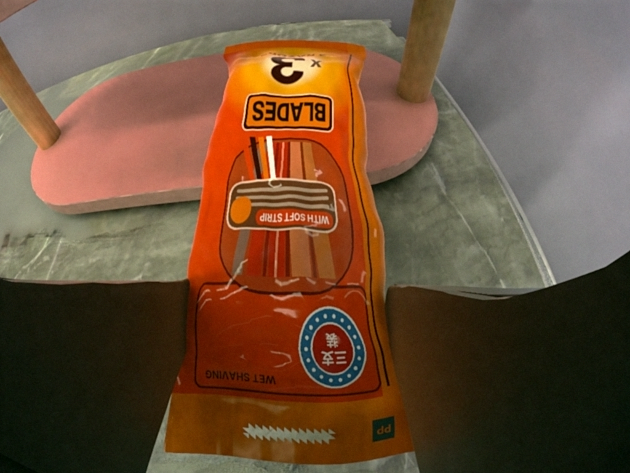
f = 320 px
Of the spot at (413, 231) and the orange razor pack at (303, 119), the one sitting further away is the spot at (413, 231).
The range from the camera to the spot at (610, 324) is 1.7 centimetres.
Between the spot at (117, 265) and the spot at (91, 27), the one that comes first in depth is the spot at (117, 265).
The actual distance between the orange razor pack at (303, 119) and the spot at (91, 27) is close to 45.4 centimetres.
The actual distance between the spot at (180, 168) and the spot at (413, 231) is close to 17.4 centimetres.
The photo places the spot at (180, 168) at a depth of 21.7 centimetres.
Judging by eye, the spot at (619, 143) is 15.8 centimetres from the camera.
